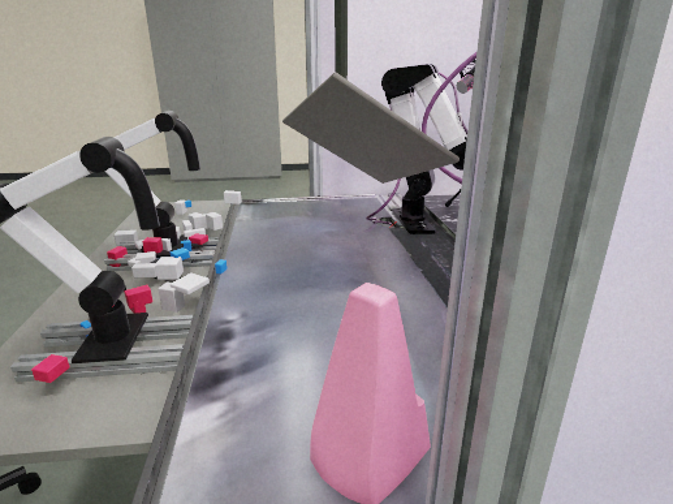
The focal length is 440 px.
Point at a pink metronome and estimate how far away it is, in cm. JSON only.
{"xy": [374, 399], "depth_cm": 41.0}
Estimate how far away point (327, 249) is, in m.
1.052
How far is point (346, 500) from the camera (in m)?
0.444
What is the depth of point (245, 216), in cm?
129.3
